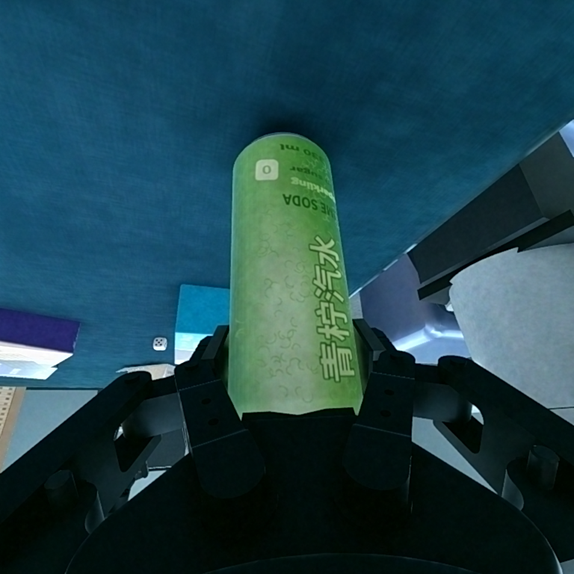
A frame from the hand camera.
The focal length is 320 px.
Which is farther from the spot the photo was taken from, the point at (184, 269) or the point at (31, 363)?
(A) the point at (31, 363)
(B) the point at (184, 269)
(A)

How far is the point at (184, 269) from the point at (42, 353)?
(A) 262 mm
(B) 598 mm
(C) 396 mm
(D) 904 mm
(A)

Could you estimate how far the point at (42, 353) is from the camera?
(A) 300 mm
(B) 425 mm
(B)

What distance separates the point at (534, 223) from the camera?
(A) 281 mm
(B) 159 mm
(A)

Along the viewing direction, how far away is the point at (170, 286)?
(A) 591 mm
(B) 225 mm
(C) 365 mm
(C)

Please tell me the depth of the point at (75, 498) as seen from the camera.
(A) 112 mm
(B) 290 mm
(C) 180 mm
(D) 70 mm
(D)

